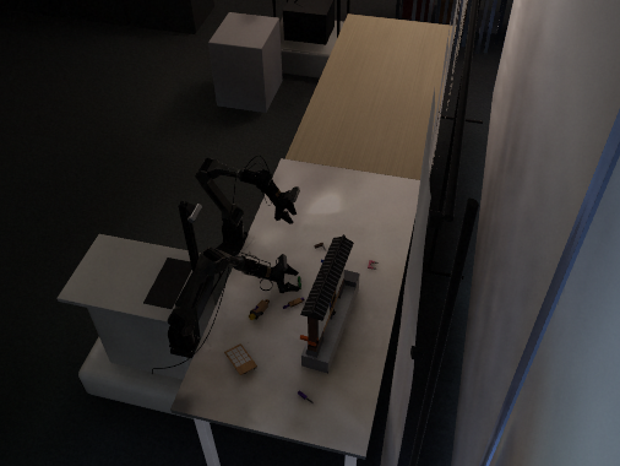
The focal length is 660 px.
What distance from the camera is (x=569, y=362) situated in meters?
1.123

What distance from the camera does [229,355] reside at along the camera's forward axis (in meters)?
2.607

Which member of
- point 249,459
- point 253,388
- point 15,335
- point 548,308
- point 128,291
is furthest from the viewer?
point 15,335

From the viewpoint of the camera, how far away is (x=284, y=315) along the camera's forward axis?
274.9cm

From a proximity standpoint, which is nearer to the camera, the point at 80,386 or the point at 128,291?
the point at 128,291

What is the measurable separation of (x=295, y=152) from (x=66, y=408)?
5.735 feet

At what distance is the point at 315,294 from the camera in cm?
237.3

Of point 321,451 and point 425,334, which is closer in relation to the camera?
point 321,451

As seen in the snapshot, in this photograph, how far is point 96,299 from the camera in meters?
2.840

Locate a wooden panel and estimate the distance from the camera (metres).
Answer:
[240, 366], 2.554 metres

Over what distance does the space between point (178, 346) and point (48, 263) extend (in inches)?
68.52

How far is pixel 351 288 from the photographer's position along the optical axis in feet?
9.007

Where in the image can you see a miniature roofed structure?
(344, 282)

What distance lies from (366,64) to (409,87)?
349mm

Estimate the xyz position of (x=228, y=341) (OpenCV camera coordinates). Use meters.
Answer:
(-0.330, 0.439, 2.665)

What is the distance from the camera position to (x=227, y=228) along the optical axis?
2.919 metres

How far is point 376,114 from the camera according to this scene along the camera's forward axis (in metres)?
3.697

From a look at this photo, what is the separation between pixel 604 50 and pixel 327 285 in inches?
52.75

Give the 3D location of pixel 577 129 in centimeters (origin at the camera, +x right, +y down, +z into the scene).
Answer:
(58.1, -22.5, 142.9)
